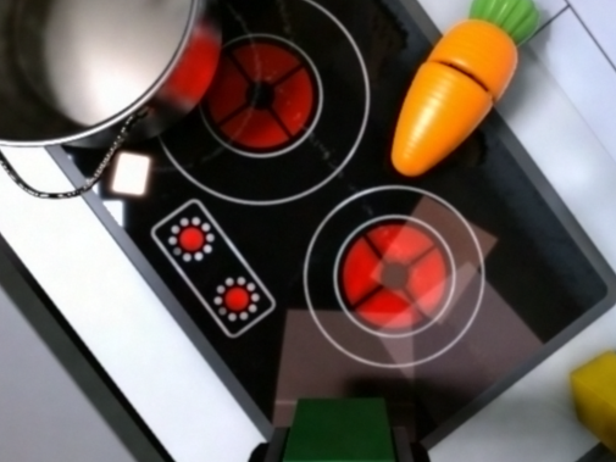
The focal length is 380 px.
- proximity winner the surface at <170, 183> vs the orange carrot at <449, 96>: orange carrot at <449, 96>
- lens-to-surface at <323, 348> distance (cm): 19.4
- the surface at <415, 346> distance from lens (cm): 19.0
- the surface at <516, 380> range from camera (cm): 18.8
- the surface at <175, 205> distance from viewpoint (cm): 19.4
